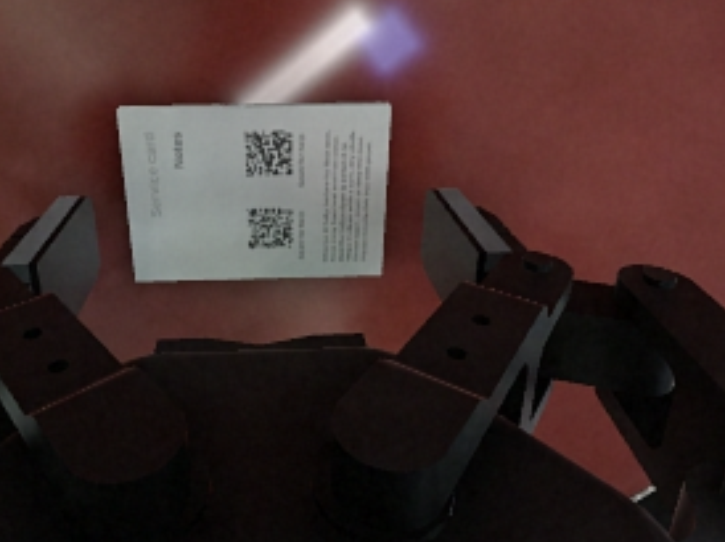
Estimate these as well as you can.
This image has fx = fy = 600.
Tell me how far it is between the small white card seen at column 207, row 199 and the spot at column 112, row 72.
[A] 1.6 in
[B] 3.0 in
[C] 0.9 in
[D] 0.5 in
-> A
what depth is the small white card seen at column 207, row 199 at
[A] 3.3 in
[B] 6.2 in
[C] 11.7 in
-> B
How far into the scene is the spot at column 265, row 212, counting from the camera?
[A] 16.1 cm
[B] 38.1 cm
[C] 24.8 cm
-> A
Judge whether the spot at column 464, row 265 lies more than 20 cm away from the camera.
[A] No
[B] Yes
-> A
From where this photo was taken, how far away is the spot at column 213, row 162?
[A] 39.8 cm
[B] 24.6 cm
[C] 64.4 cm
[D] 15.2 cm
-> D
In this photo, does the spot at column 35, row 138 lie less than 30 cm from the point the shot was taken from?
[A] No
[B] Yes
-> B
